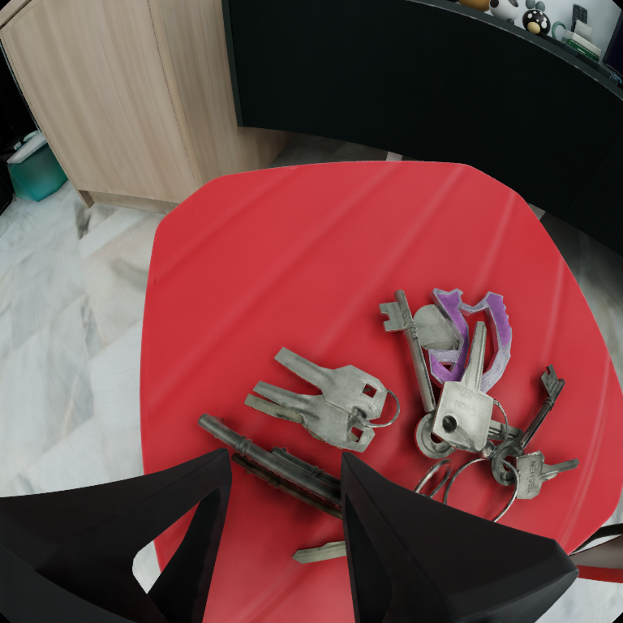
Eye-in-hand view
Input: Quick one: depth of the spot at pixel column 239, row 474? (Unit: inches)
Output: Approx. 4.0 in
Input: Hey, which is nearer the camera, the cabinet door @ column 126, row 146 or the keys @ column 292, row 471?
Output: The keys
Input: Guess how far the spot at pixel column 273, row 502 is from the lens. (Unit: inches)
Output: Approx. 3.8 in
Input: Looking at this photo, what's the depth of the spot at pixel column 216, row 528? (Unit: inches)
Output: Approx. 2.7 in
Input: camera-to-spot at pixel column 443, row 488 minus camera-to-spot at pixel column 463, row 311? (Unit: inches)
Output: Approx. -1.3 in
